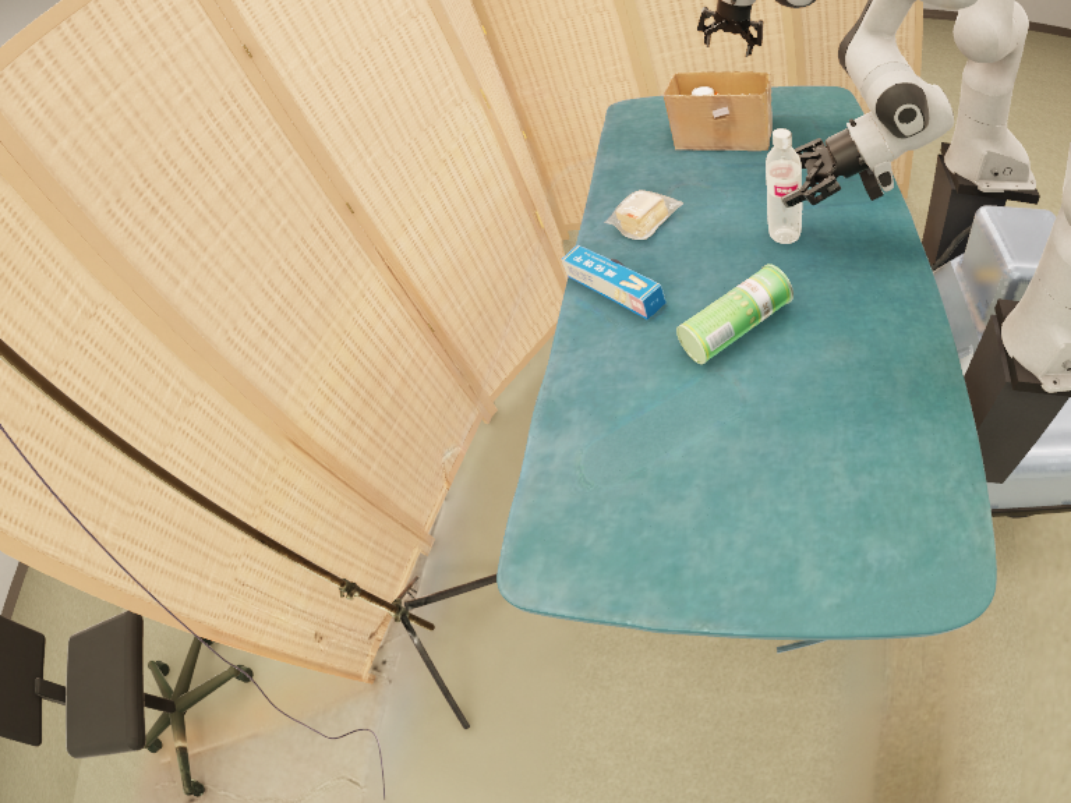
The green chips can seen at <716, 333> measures 6 cm across.
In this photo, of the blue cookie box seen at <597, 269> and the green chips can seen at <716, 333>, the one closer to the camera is the green chips can.
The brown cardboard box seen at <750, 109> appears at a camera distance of 102 cm.
